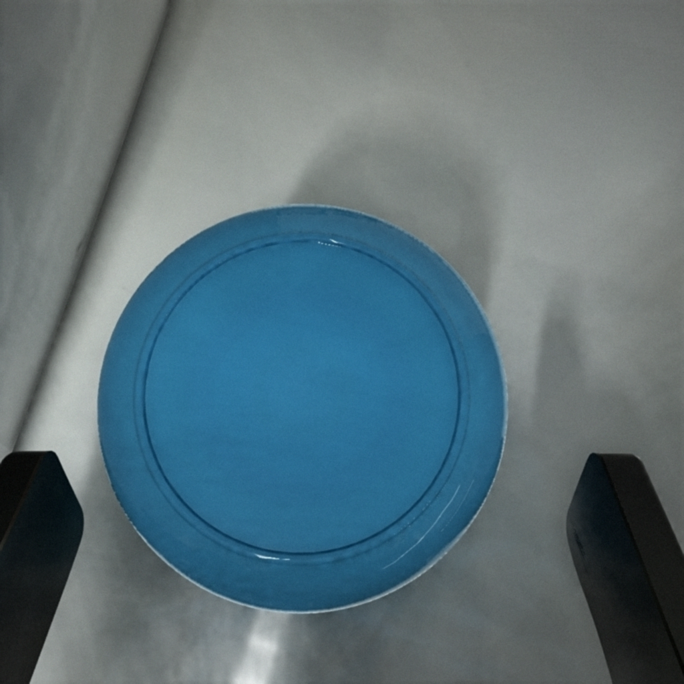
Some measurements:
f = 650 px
(1) gripper to the spot at pixel (x=520, y=425): go left or go right?
A. left B. right
Solution: B
(2) How far ahead of your fingertips is the spot at pixel (x=356, y=94), counting only the way the gripper faces?
A. 232mm B. 114mm C. 473mm D. 966mm
Solution: B
(3) How far apart are the jaw tips and the spot at pixel (x=672, y=31)?
A. 264mm B. 407mm C. 171mm D. 629mm
Solution: C
